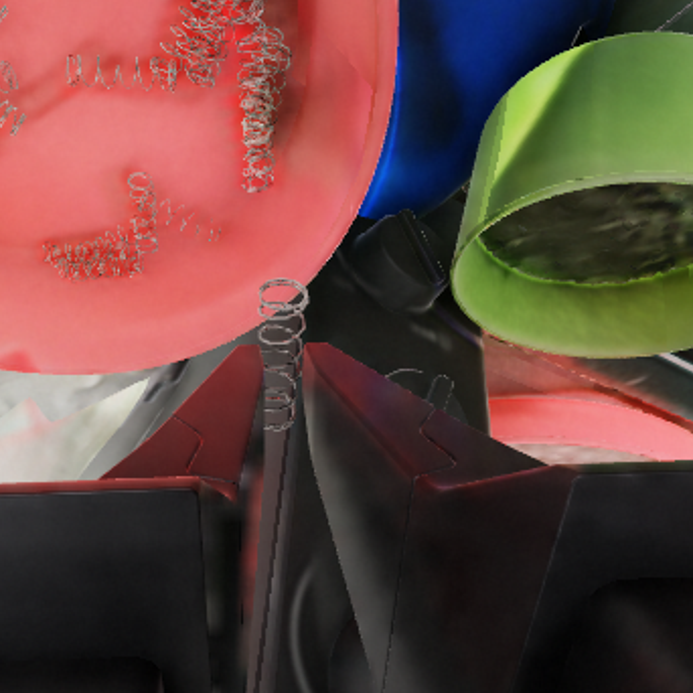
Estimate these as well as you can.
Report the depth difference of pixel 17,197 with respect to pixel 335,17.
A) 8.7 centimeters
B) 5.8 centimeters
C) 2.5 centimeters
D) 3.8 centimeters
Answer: B
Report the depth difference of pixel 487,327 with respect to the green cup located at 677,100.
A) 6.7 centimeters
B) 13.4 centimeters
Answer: A
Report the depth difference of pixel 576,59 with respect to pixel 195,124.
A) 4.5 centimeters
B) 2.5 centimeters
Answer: A
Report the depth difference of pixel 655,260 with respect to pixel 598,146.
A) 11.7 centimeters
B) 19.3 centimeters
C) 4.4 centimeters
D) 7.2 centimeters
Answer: D
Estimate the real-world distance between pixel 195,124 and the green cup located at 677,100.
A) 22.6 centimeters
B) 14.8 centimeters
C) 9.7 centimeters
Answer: B
